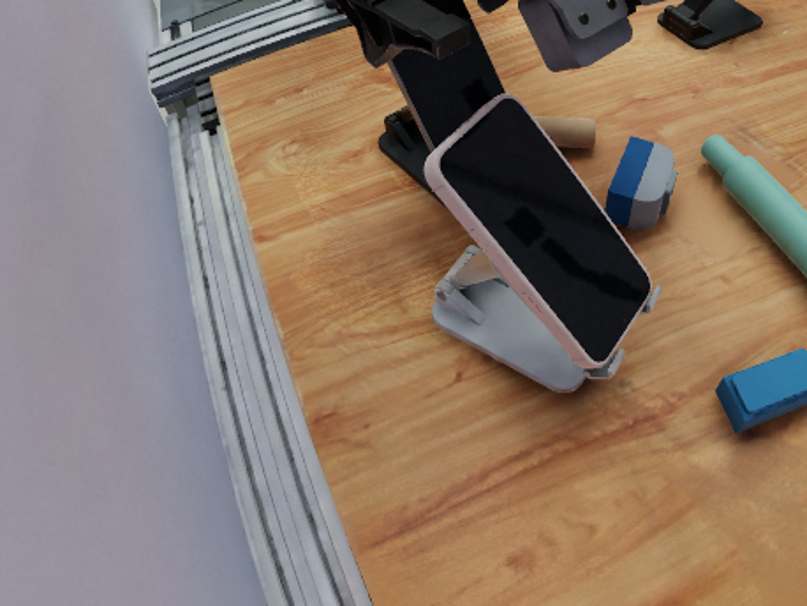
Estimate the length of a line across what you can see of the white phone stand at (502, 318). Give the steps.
True size ≈ 11.1 cm
Opposite edges: (444, 277), (585, 376)
Size in pixels = √((585 - 444)² + (376 - 277)²) = 172 px
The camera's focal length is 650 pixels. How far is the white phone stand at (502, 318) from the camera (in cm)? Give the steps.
Depth = focal length · true size / size in pixels = 650 · 11.1 / 172 = 41.9 cm
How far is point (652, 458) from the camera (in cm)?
36.7
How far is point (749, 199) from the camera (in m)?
0.449
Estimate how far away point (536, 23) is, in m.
0.279
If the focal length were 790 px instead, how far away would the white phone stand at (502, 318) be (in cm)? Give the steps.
Depth = focal length · true size / size in pixels = 790 · 11.1 / 172 = 51.0 cm
